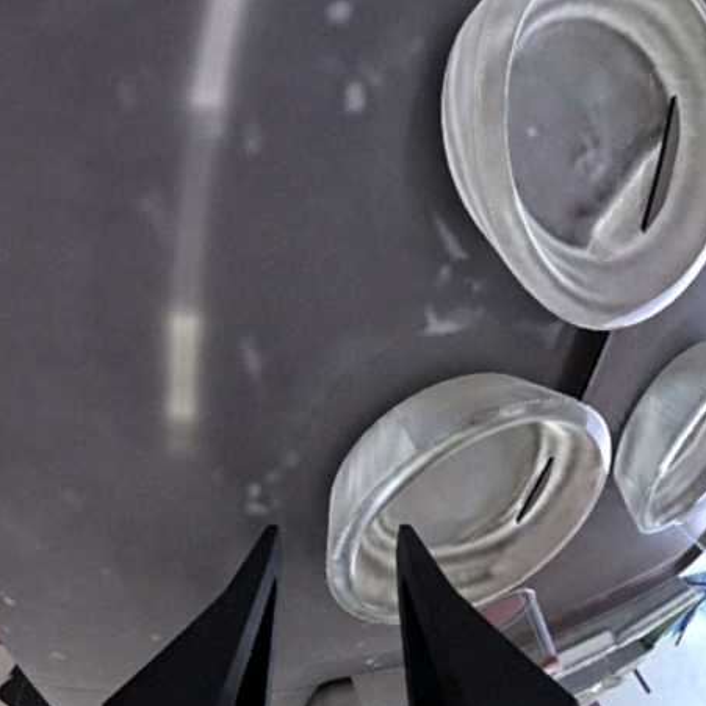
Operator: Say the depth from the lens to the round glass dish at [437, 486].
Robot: 15.3 cm.
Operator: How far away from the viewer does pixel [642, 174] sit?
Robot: 11.7 cm.
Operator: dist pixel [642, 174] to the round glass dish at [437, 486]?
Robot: 12.7 cm.
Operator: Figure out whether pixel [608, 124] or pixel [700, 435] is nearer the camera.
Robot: Pixel [608, 124].
